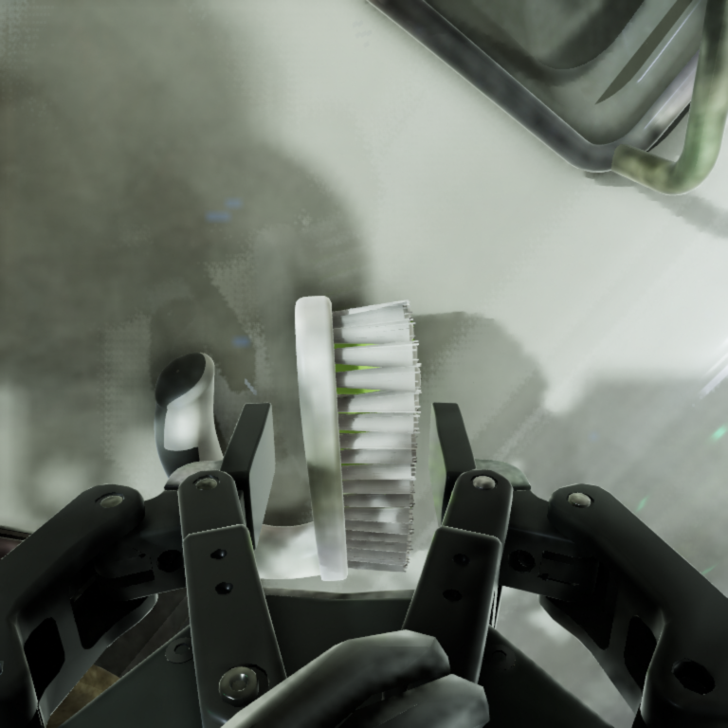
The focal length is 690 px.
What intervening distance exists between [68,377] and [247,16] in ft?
0.323

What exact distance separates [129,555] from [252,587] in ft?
0.136

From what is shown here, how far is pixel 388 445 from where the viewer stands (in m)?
0.173

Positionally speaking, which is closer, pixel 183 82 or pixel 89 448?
pixel 183 82

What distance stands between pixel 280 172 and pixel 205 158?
0.017m

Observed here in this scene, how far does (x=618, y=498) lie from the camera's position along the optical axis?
22.6 cm

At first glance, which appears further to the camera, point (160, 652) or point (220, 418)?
point (220, 418)

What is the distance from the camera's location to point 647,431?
222mm

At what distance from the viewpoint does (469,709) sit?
2.44 inches

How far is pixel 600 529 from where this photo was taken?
5.11 inches

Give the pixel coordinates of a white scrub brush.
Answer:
(351, 524)

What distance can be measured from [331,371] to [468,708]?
0.334 ft

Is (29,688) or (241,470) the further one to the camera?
(241,470)

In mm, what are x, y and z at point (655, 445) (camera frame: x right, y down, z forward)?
(93, 26, 221)

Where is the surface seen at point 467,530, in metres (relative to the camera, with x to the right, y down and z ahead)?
(0.019, 0.031, 0.130)

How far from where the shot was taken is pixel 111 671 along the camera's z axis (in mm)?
282

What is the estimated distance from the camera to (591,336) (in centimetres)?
22.0

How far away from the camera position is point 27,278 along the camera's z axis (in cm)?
15.9
